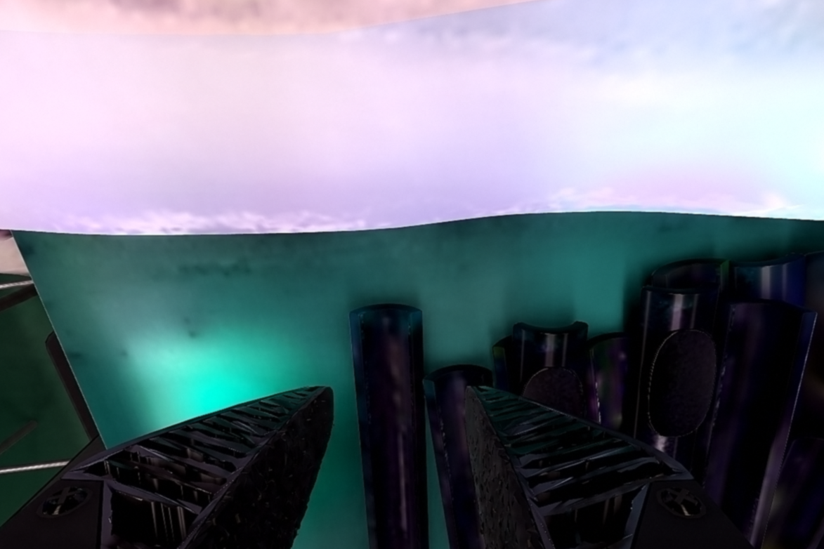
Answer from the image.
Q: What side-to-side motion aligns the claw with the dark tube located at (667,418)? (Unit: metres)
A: 0.080 metres right
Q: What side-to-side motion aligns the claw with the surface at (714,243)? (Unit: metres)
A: 0.095 metres right
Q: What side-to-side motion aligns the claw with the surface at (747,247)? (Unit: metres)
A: 0.106 metres right
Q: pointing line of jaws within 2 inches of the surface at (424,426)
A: yes
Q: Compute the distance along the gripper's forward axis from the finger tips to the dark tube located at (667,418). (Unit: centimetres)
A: 1.7 centimetres
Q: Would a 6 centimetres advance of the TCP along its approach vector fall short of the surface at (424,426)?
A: no
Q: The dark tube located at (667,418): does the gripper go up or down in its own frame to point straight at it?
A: down
